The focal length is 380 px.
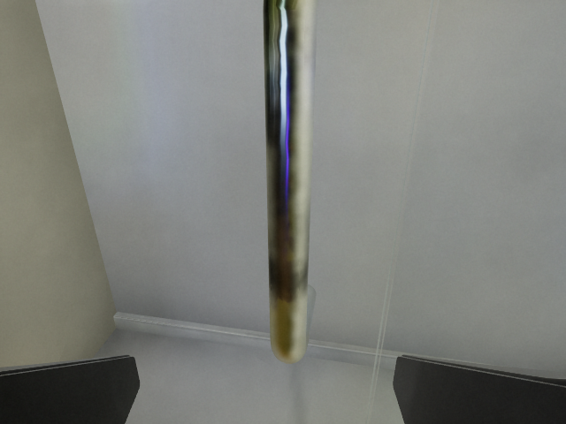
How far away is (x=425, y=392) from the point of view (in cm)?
8.7

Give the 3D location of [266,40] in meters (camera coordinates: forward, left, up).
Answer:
(0.133, 0.006, 0.059)

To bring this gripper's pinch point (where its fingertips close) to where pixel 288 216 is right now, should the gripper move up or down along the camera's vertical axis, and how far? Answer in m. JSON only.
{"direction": "up", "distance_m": 0.043}

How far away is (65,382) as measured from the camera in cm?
7.5

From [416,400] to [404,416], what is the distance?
0.012m

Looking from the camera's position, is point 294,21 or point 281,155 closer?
point 294,21

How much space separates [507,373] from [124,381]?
8.9 centimetres

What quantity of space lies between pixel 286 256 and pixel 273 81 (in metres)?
0.073

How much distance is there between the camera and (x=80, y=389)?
3.16 inches

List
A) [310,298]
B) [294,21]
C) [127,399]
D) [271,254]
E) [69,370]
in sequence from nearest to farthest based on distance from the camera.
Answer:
1. [69,370]
2. [127,399]
3. [294,21]
4. [271,254]
5. [310,298]

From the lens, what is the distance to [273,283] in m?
0.179

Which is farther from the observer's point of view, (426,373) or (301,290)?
(301,290)

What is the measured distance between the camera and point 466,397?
0.070 metres

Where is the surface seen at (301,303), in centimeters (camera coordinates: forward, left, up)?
(18.4, -0.9, -4.4)

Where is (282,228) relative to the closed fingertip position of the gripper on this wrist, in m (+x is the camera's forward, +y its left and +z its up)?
(0.052, -0.005, 0.038)

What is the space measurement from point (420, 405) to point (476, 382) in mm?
29

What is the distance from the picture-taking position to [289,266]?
171 mm

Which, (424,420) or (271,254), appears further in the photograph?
(271,254)

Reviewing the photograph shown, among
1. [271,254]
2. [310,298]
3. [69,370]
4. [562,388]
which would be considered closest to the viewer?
[562,388]

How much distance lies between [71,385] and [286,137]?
0.102 meters

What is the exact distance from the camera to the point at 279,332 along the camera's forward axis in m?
0.191

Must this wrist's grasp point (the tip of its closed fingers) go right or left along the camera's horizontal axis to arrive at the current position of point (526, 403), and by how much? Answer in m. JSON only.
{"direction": "right", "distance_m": 0.039}

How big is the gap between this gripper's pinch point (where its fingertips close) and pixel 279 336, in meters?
0.083

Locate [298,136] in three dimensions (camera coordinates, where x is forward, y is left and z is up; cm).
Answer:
(14.4, -0.6, 2.8)

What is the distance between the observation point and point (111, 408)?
94mm

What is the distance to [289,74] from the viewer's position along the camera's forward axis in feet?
0.438

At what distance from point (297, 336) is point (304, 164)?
0.090 meters
